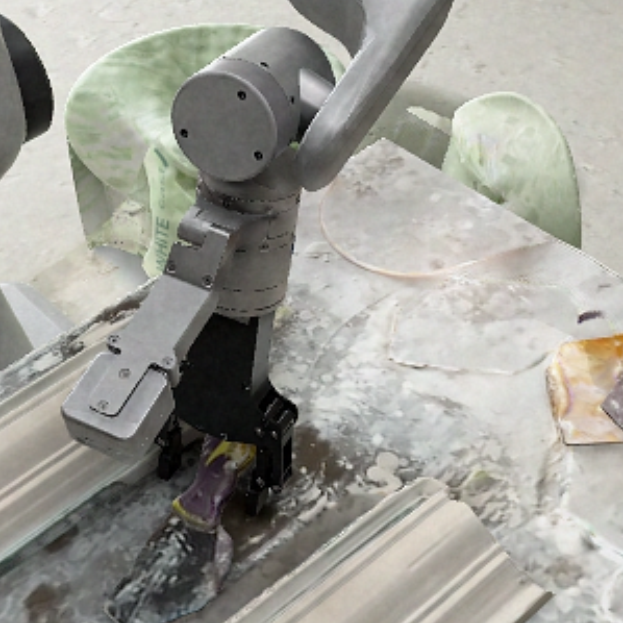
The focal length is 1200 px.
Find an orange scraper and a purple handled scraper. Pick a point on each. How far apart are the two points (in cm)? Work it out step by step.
Orange scraper: pixel (571, 367), depth ≈ 83.7 cm
Purple handled scraper: pixel (173, 559), depth ≈ 71.3 cm
Gap in the image plane ≈ 28.7 cm
Depth gap = 83.7 - 71.3 = 12.4 cm
Distance = √(gap in the image plane² + depth gap²) = √(28.7² + 12.4²) = 31.3 cm
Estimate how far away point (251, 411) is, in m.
0.70
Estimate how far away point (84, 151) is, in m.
1.81
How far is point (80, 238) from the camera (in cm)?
200.7
